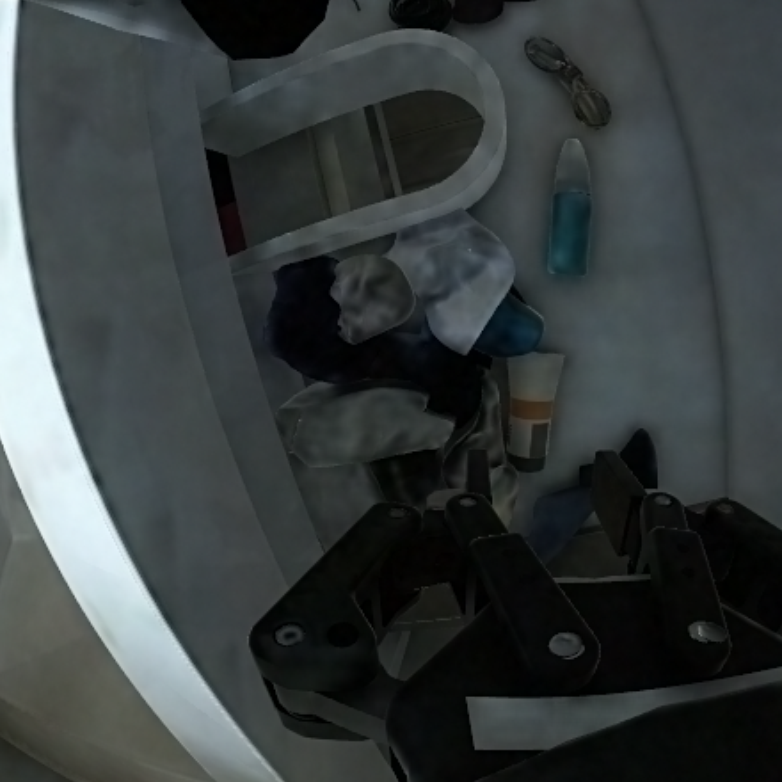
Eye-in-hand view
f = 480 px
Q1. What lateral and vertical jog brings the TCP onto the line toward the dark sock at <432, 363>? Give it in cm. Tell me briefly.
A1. 4.5 cm left and 0.3 cm up, then it's aligned.

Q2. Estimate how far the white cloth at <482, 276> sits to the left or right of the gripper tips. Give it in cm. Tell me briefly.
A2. 1.4 cm left, approximately.

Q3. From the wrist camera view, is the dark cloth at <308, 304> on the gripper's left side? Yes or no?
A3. yes

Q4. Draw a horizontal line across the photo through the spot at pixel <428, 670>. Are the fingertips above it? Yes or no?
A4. Yes.

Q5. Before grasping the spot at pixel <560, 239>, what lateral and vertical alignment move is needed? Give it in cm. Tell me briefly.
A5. Adjust 3.7 cm right and 8.6 cm up.

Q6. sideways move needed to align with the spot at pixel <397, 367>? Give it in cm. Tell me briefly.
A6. Estimate: 6.9 cm left.

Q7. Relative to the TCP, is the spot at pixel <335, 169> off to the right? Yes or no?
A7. no

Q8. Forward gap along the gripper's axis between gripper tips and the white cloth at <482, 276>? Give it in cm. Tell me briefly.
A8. 13.0 cm.

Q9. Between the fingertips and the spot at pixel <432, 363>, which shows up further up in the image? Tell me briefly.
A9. The spot at pixel <432, 363> is further up in the image.

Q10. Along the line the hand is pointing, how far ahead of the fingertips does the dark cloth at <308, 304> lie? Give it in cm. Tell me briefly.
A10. 14.7 cm in the pointing direction.

